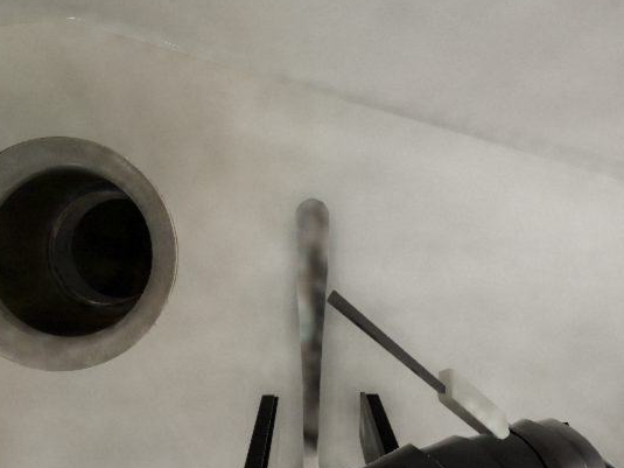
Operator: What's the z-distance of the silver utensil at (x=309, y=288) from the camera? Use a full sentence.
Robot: From the lens, the silver utensil at (x=309, y=288) is about 9.6 cm away.
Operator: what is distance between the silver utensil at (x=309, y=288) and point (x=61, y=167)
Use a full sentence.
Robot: The distance of the silver utensil at (x=309, y=288) from point (x=61, y=167) is about 14.0 cm.
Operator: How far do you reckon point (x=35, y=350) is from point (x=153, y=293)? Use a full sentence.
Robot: From point (x=35, y=350) to point (x=153, y=293) it is 6.6 cm.
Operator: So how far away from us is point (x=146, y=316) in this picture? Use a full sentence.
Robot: The depth of point (x=146, y=316) is 10.9 cm.
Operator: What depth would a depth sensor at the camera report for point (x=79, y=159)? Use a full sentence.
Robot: The distance between the camera and point (x=79, y=159) comes out to 10.7 cm.
